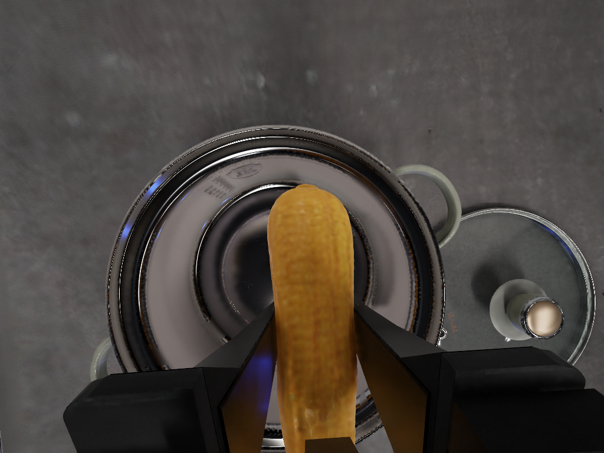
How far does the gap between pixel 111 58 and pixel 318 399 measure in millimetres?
418

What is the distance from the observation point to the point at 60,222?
298 mm

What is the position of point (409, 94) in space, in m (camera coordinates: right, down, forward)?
(0.136, -0.167, 0.308)

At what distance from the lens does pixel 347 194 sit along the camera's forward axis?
0.747 feet

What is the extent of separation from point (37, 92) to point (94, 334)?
304 millimetres

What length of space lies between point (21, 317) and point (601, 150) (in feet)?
2.476

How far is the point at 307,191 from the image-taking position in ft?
0.357

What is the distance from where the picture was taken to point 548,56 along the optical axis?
1.022 feet

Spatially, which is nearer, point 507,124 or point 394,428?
point 394,428

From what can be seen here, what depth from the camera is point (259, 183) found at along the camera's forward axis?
0.832 feet

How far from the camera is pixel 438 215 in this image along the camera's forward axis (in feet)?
1.012

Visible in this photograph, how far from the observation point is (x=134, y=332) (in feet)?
0.573

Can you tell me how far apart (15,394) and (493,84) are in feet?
2.318

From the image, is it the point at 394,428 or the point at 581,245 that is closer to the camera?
the point at 394,428

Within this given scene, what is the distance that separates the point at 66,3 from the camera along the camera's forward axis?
0.298m

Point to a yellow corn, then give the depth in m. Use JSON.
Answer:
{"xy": [299, 236], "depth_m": 0.101}

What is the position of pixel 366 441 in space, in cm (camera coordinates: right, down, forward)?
(8.1, 27.0, 30.6)

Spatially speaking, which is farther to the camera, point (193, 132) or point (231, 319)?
point (193, 132)
